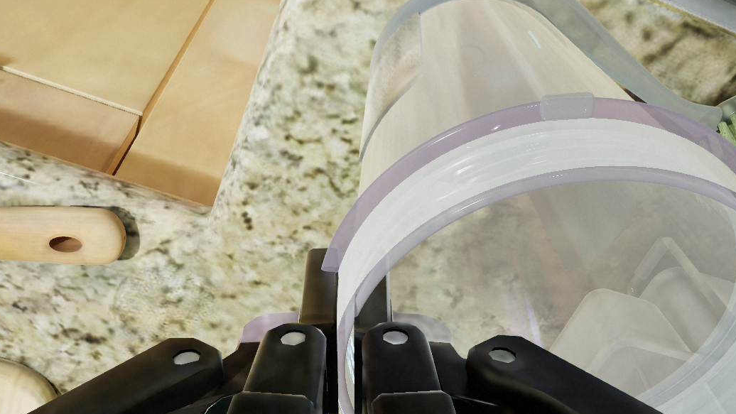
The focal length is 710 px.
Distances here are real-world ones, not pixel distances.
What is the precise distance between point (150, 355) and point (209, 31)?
0.629m

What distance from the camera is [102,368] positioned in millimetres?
436

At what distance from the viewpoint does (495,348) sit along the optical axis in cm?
12.8

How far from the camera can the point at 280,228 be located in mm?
383

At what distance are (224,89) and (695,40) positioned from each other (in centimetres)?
39.3

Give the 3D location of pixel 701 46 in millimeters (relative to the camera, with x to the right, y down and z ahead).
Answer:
(156, -75, 334)

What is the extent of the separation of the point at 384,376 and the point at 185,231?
0.293 meters

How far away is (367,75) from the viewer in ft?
1.109

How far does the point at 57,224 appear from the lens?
35.8 cm

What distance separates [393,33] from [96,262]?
0.219 meters

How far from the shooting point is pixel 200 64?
634 mm

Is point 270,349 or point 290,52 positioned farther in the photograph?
point 290,52

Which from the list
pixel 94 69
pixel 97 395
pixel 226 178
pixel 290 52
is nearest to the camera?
pixel 97 395

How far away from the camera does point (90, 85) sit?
52.7cm

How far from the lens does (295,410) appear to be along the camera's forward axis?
0.099 m

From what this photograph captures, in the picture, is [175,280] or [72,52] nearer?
[175,280]

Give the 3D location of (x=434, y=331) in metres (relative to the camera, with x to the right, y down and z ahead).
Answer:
(0.013, 0.024, 0.138)
